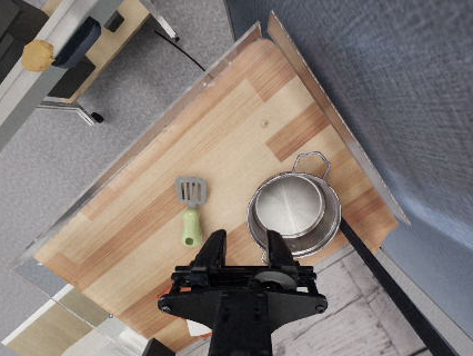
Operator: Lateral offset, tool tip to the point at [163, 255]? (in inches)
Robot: 4.4 in to the left
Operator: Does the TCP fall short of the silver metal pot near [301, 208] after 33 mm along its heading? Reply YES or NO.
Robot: YES
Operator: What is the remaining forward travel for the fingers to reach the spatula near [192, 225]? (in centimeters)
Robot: 4.0 cm
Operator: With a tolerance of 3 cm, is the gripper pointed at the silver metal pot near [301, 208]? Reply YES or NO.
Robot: NO
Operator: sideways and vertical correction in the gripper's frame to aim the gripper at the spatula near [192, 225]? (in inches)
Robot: 2.5 in to the left / 0.4 in down
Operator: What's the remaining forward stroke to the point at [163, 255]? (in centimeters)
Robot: 5.5 cm
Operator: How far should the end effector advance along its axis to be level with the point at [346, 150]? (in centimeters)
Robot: 5.7 cm
